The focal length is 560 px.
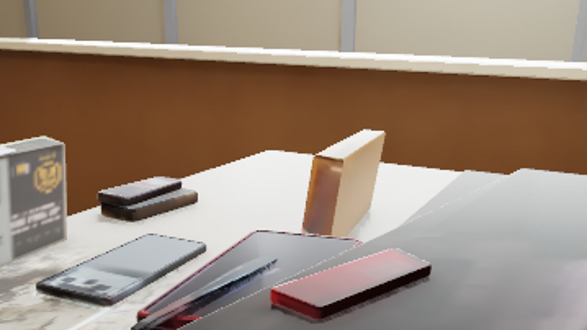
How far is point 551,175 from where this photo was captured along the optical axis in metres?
0.390

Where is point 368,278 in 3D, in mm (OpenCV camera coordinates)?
(27, 41, 198)

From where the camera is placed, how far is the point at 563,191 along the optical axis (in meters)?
0.344

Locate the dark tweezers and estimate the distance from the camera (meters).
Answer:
(223, 285), 0.344 meters

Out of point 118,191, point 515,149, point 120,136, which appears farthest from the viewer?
point 120,136

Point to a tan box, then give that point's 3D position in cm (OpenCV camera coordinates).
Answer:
[340,211], at (4.7, 4.6, 54.6)

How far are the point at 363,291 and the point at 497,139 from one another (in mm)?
1089

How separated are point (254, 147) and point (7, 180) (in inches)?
37.88

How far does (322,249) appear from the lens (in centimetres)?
41.9

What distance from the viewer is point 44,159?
21.54 inches

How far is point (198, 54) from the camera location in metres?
1.460

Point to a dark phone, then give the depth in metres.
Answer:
(149, 185), 0.703 metres

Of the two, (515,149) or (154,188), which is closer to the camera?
(154,188)

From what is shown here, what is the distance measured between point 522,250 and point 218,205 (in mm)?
522

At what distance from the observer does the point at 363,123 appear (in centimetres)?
131.8

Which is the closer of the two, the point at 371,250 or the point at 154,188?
the point at 371,250

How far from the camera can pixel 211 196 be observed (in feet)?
2.500

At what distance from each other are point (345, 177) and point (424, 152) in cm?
77.6

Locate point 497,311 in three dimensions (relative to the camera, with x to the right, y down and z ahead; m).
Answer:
(0.070, 0.050, 0.184)

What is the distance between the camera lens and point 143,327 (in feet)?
0.958
